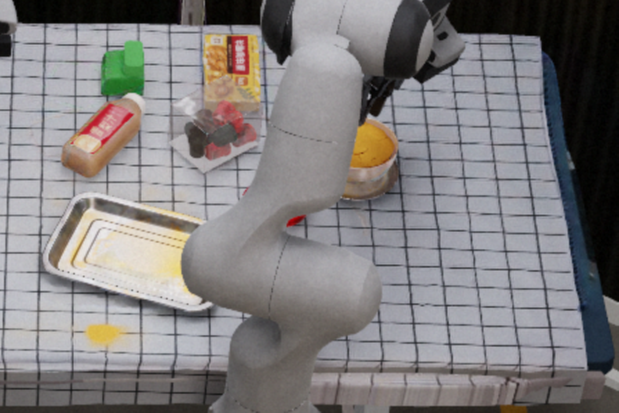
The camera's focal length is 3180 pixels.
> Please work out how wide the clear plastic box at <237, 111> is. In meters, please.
The real-world width of the clear plastic box at <237, 111> is close to 0.14 metres.
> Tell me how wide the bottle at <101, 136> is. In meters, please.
The real width of the bottle at <101, 136> is roughly 0.06 metres.
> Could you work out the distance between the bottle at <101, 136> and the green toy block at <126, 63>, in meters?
The 3D distance between the bottle at <101, 136> and the green toy block at <126, 63> comes to 0.15 metres.
